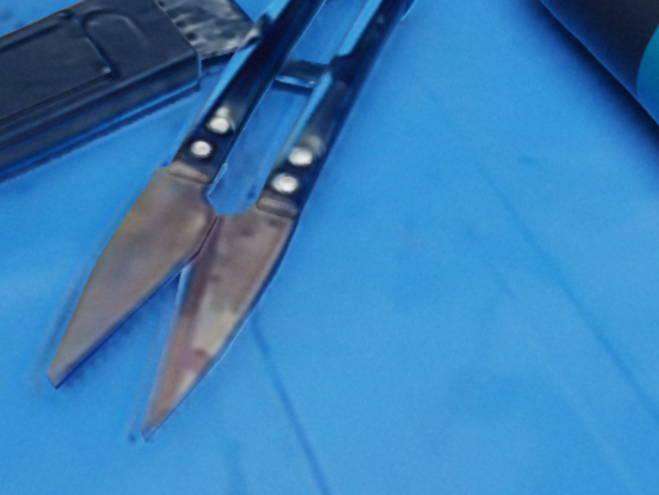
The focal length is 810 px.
Input: Let me know the depth of the thread snips at (209, 305). Tell me briefly.
Output: It's about 0.124 m away.
Input: Estimate depth: the surface at (228, 133). Tell me briefly.
Output: Estimated at 0.142 m.
Input: I need to know: is the surface at (171, 197) over 0.2 m from the camera? Write 1 for yes and 0 for no.
Output: 0
Input: How far apart are the thread snips at (209, 305) and the surface at (171, 197) in real space, point to point? Tell me briefly.
Output: They're about 0.021 m apart.
Input: What distance separates the surface at (45, 137) from the camera? Tell me briefly.
Output: Approximately 0.139 m.
Input: The surface at (254, 97) is how far from the surface at (45, 137)? Tell me briefly.
Output: 0.036 m or so.
Input: If you stretched a string from the surface at (228, 133) straight to the surface at (283, 212), how long would it be? Tell me briefly.
Output: It comes to 0.018 m.
